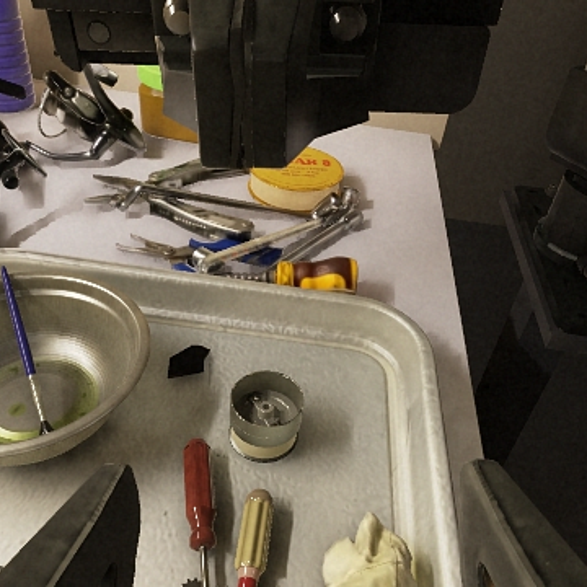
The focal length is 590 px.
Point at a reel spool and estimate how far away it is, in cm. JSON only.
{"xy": [268, 421], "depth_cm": 32.3}
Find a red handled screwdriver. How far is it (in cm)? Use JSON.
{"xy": [203, 460], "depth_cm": 30.5}
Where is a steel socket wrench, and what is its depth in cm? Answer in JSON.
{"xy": [211, 263], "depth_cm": 42.5}
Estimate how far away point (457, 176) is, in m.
1.923
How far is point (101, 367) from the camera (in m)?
0.359
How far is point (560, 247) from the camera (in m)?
0.461
